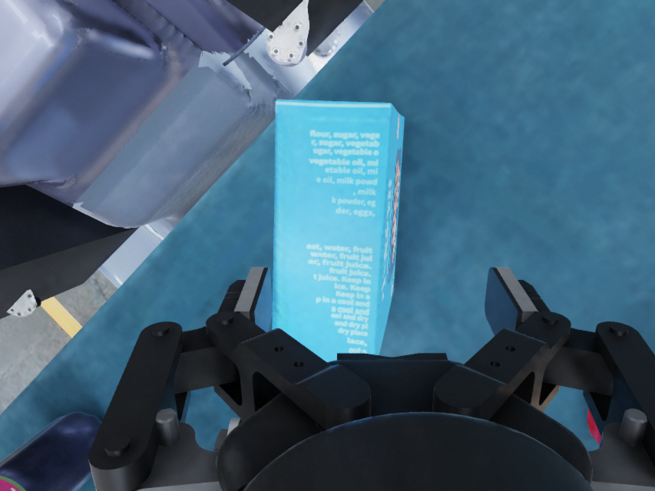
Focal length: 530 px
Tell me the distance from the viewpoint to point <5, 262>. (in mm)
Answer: Seen from the camera, point <5, 262> lies at a depth of 575 mm.
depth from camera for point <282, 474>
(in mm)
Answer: The depth of point <282, 474> is 87 mm.
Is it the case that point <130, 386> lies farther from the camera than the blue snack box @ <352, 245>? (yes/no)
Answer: no
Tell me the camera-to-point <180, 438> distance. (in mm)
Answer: Point <180, 438> lies at roughly 130 mm from the camera.
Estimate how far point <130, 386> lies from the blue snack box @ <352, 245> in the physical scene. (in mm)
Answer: The Euclidean distance from the blue snack box @ <352, 245> to point <130, 386> measures 145 mm.
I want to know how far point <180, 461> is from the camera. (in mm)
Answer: Looking through the camera, point <180, 461> is about 123 mm away.
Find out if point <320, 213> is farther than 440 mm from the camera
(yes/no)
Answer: no
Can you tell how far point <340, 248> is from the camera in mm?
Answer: In this image, the depth of point <340, 248> is roughly 265 mm.
